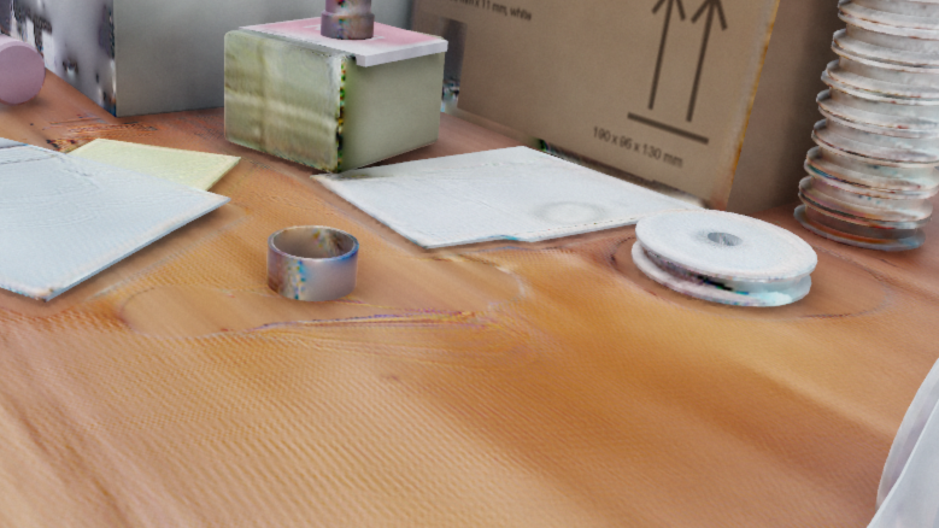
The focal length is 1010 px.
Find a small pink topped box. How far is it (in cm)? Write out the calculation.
Location: (379, 111)
Opposite edges: (224, 86), (441, 105)
Span in the image = sqrt((441 - 224)^2 + (105 - 86)^2) = 218 px
Actual span: about 9.0 cm
Distance from the camera = focal length * actual span / span in the image = 1010 * 9.0 / 218 = 41.7 cm
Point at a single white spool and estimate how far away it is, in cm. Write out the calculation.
Location: (702, 254)
Opposite edges: (637, 240), (809, 275)
Span in the image = sqrt((809 - 637)^2 + (275 - 240)^2) = 176 px
Actual span: about 5.2 cm
Distance from the camera = focal length * actual span / span in the image = 1010 * 5.2 / 176 = 29.8 cm
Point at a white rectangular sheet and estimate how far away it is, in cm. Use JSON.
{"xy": [12, 205], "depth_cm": 32.5}
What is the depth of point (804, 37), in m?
0.360
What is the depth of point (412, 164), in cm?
40.3
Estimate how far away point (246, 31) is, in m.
0.399
